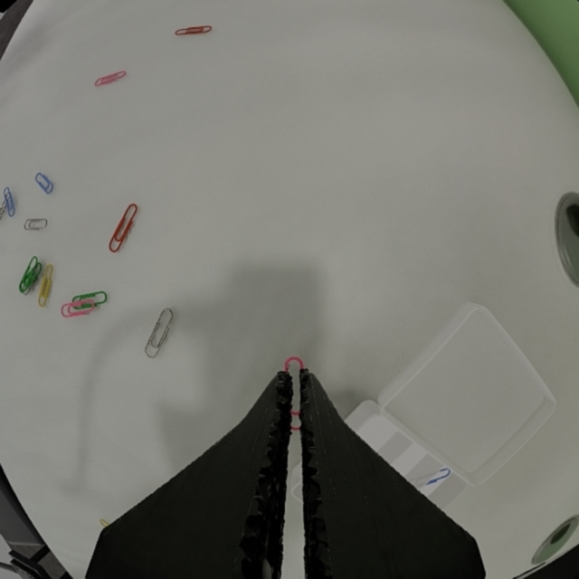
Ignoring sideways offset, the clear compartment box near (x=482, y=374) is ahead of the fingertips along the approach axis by 1 cm.
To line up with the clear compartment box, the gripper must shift right.
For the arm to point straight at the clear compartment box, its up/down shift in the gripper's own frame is 1 cm down.
